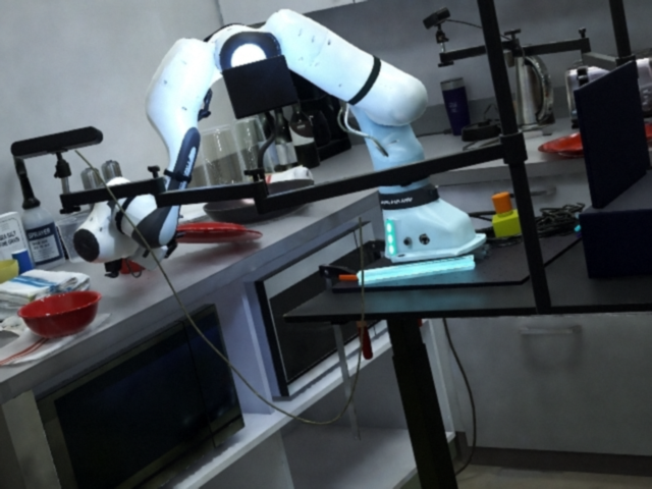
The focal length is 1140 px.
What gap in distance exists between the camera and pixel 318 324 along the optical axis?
2.943m

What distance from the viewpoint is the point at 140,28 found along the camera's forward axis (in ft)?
11.562

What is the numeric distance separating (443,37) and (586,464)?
1.260 meters

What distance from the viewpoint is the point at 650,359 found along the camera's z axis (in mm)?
2991

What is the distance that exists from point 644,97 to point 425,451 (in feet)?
4.193

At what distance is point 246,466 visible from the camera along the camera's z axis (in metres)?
2.886

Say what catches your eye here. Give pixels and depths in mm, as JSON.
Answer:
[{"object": "spray bottle", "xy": [34, 228], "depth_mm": 3010}, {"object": "dark blue flask", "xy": [452, 90], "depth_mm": 3675}, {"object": "red bowl", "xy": [52, 323], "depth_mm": 2201}, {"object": "red plate", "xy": [238, 234], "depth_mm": 2766}, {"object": "dark box", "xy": [618, 233], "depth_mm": 2064}]

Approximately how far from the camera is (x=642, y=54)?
10.588ft

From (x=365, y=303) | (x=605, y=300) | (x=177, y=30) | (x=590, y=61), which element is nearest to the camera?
(x=605, y=300)

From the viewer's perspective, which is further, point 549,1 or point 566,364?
point 549,1

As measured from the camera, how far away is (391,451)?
10.960 feet

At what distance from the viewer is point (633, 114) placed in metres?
2.262

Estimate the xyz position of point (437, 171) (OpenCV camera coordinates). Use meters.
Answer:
(0.191, -0.125, 1.952)

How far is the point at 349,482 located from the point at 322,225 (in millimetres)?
792

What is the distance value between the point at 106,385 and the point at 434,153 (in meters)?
1.513

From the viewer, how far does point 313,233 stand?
2837 mm

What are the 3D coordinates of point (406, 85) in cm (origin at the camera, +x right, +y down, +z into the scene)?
(16.3, -32.0, 228.7)

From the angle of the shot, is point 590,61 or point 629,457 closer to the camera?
point 590,61
